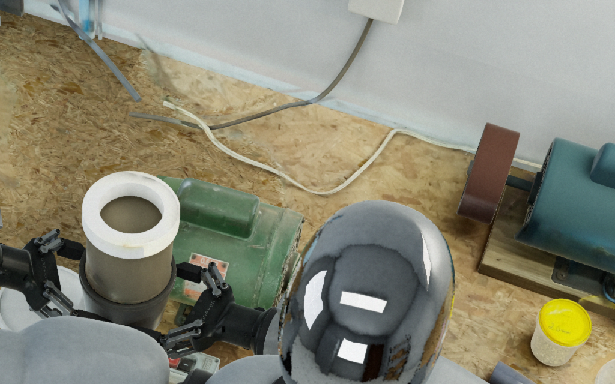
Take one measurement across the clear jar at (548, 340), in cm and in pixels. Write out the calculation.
Real size ≈ 6.3 cm
Edge pixels: (534, 331), (572, 355)
Size in pixels = √((572 − 534)² + (355 − 331)²) = 45 px
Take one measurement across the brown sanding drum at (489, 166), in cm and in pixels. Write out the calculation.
Real size ≈ 14.3 cm
Edge pixels: (472, 220), (502, 126)
Size in pixels = √((502 − 472)² + (220 − 126)²) = 99 px
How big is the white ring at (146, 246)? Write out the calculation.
Real size ≈ 11.3 cm
Edge pixels: (82, 214), (180, 214)
Size in pixels = 180 − 82 = 98 px
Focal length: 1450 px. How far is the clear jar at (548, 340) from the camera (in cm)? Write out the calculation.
Depth = focal length × real size ÷ size in pixels = 1450 × 6.3 ÷ 45 = 203.0 cm
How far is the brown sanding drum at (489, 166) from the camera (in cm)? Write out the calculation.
Depth = focal length × real size ÷ size in pixels = 1450 × 14.3 ÷ 99 = 209.4 cm
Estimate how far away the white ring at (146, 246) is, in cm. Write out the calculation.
Depth = focal length × real size ÷ size in pixels = 1450 × 11.3 ÷ 98 = 167.2 cm
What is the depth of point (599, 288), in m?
2.136
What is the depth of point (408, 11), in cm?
212.4
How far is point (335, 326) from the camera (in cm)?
107.6
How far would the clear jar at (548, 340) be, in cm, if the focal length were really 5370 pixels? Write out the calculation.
Depth = focal length × real size ÷ size in pixels = 5370 × 6.3 ÷ 45 = 751.8 cm
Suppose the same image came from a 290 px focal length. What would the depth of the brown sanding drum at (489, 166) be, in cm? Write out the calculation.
Depth = focal length × real size ÷ size in pixels = 290 × 14.3 ÷ 99 = 41.9 cm
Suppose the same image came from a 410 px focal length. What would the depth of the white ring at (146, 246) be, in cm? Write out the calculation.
Depth = focal length × real size ÷ size in pixels = 410 × 11.3 ÷ 98 = 47.3 cm
